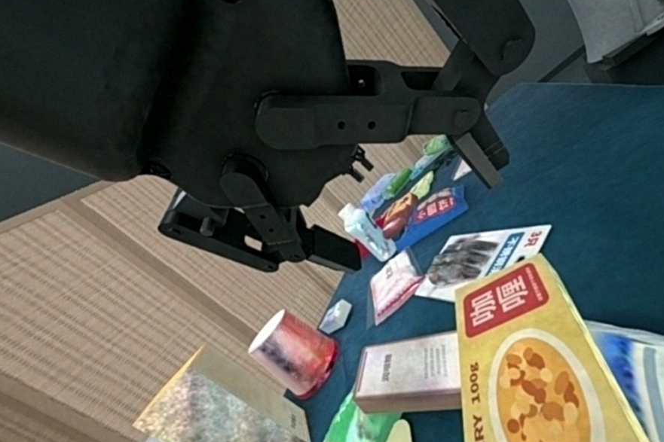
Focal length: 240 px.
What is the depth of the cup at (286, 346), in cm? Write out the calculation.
Real size ≈ 13.5 cm
Edge pixels: (263, 329), (322, 373)
Size in pixels = √((322 - 263)² + (373 - 329)²) = 74 px
Depth = focal length × real size / size in pixels = 240 × 13.5 / 74 = 43.8 cm
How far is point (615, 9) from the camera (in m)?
0.43
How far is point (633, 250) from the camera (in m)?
0.20
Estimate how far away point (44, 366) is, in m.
0.82
